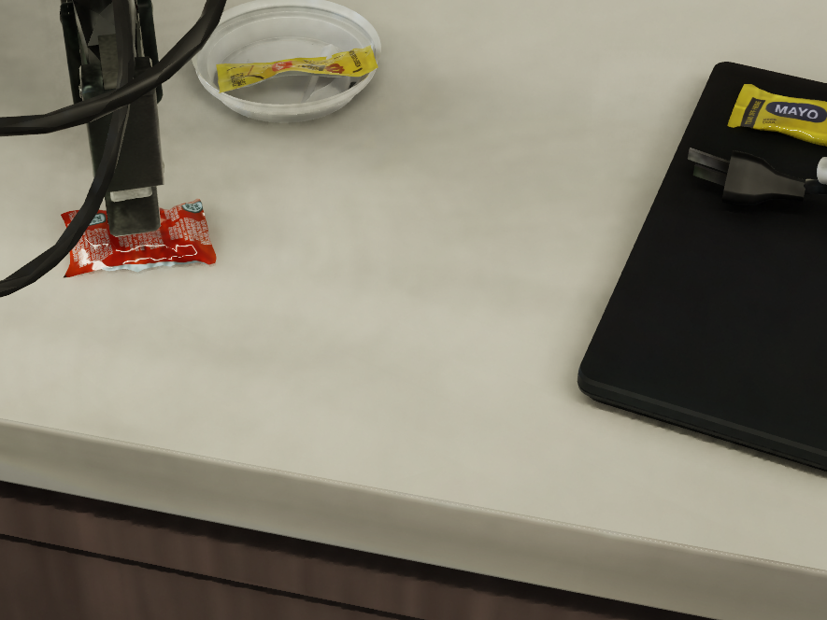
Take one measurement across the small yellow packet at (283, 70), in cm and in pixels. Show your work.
Real size: about 7.6 cm
Edges: (218, 79), (375, 59)
Size in pixels = sqrt((375 - 218)^2 + (79 - 59)^2) = 158 px
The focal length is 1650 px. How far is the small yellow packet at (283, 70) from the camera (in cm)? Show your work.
Depth = focal length * real size / size in pixels = 1650 * 7.6 / 158 = 79.4 cm
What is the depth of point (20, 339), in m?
0.69
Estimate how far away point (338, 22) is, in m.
0.84
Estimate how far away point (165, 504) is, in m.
0.66
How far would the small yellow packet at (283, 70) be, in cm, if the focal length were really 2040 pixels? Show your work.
Depth = focal length * real size / size in pixels = 2040 * 7.6 / 158 = 98.1 cm
